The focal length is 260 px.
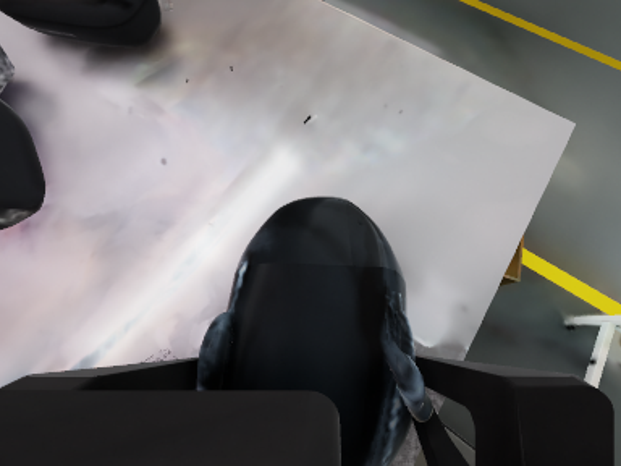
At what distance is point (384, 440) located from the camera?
91 millimetres

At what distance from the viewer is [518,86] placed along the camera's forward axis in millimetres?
1247

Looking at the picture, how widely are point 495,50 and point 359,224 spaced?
189.4cm

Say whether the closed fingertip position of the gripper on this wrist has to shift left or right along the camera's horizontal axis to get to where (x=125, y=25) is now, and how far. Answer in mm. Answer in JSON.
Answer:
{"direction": "left", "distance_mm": 171}

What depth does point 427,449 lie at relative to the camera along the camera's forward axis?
0.087 m

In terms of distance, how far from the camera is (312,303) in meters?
0.101

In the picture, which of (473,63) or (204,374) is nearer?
(204,374)

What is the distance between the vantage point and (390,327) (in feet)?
0.331

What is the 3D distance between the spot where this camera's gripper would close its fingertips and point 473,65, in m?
1.779

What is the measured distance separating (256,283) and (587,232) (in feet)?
4.822

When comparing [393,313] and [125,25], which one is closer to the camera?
[393,313]

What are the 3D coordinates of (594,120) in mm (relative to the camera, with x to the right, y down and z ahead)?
(1446, -565, 1149)

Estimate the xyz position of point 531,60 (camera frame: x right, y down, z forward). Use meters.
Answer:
(1.245, -0.959, 1.307)

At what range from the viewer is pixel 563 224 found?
3.205 feet

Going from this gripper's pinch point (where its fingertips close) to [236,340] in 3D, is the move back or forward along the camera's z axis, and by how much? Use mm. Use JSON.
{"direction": "back", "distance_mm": 25}

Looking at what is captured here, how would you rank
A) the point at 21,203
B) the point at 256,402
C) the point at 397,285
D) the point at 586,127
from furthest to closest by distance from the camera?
1. the point at 586,127
2. the point at 21,203
3. the point at 397,285
4. the point at 256,402

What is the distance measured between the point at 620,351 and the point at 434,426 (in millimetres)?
1336

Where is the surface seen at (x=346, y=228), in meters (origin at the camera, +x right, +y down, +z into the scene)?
(0.019, -0.002, 0.123)

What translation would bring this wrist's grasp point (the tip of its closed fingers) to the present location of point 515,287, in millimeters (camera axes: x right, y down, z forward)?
(791, 147, 781)

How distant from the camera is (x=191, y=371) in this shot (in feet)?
0.300

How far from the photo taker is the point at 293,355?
9.5cm

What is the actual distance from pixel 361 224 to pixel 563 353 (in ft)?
3.939

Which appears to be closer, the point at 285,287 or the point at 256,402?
the point at 256,402

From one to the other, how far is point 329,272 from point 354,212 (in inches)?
1.61

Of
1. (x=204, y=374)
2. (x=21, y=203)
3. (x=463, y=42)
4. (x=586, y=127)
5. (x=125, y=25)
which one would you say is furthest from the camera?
(x=463, y=42)

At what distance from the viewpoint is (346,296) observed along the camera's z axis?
0.103 metres

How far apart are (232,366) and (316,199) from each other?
8.4 cm
